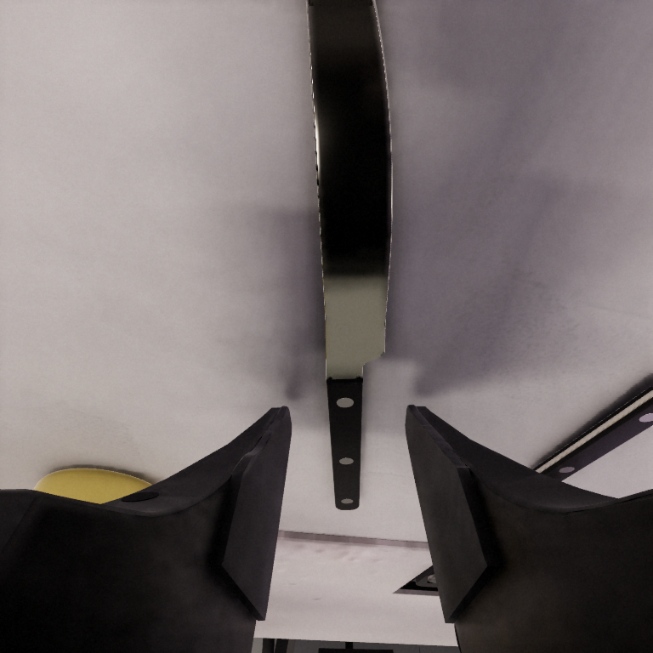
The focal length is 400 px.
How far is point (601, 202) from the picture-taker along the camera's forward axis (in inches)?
3.77

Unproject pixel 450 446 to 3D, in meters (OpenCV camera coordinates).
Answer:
(0.031, 0.030, 0.099)

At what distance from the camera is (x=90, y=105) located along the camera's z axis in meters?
0.082

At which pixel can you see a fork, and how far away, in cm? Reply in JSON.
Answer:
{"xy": [623, 428], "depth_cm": 15.1}

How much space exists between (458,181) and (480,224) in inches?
0.55

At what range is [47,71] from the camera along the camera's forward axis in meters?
0.078

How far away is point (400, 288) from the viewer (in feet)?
0.379

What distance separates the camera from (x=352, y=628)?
1.655 ft

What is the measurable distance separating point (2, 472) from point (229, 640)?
19.1 cm

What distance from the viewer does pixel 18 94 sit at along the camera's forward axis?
8.1cm

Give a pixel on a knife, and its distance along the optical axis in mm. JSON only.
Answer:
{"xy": [359, 306], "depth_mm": 116}

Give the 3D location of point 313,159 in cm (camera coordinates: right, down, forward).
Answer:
(-0.3, -3.8, 8.9)

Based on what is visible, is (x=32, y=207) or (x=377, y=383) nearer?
(x=32, y=207)

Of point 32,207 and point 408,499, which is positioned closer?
point 32,207

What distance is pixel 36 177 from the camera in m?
0.093

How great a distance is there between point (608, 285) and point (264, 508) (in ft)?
0.375

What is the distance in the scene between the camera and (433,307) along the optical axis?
0.396 feet

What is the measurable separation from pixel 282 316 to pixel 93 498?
141 mm
